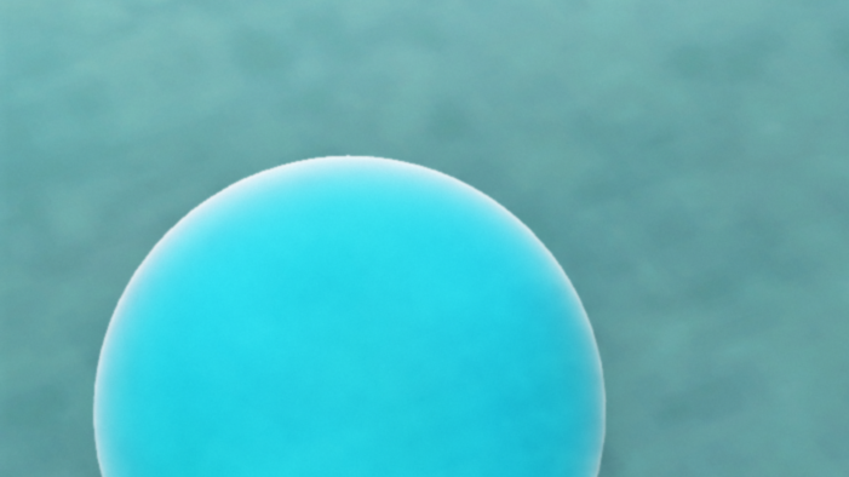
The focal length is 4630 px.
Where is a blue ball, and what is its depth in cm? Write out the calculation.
Location: (431, 466)
Edge pixels: (93, 411), (605, 411)
Size in the image = 605 - 93 = 512 px
Actual size: about 6.3 cm
Depth = focal length * actual size / size in the image = 4630 * 6.3 / 512 = 57.0 cm
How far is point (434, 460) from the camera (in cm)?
55.3
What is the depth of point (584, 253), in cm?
65.2
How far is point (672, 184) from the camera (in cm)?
66.3
